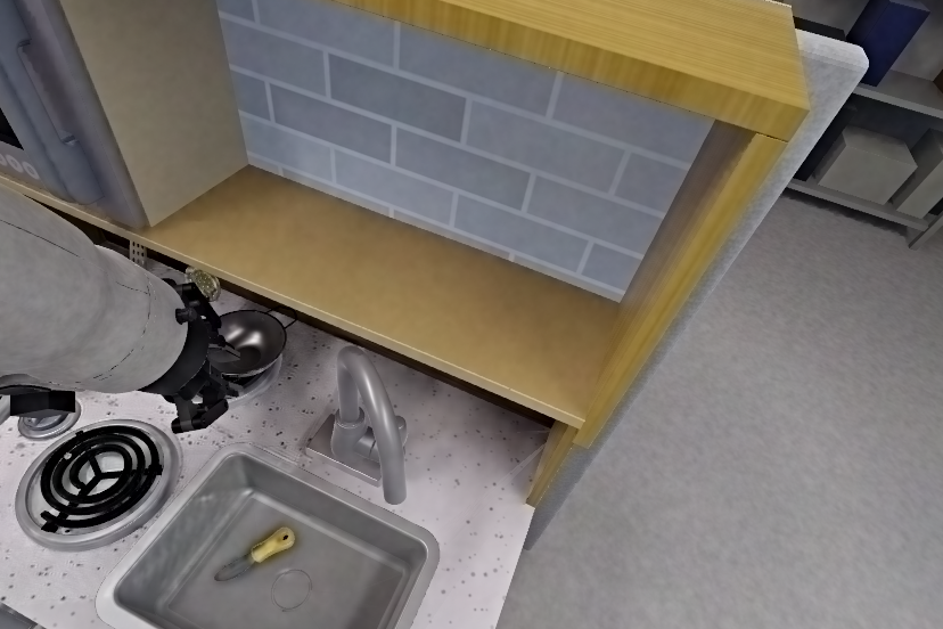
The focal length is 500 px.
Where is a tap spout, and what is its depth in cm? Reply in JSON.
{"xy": [351, 362], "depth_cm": 37.8}
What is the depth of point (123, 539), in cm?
46.1
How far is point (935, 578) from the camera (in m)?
1.208
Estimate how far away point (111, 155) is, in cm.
33.9
